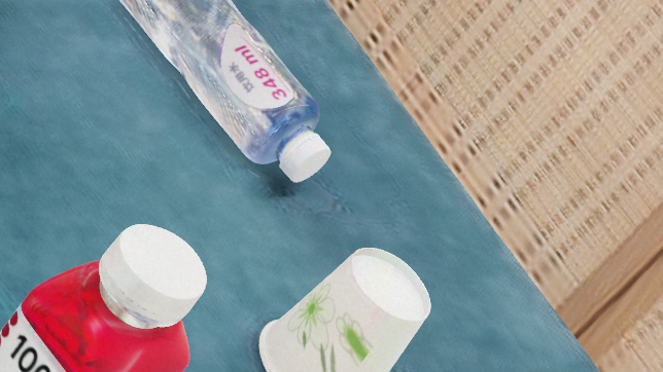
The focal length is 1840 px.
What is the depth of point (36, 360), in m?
0.762
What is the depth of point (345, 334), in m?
1.019
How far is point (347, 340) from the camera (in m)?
1.020
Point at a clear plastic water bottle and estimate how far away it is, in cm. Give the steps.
Pixel: (276, 115)
Edges: (191, 87), (258, 32)
Apparent size = √((258 − 191)² + (87 − 32)²) = 87 px
Real size ≈ 5.5 cm
Distance from the camera = focal length × real size ÷ apparent size = 1840 × 5.5 ÷ 87 = 116.3 cm
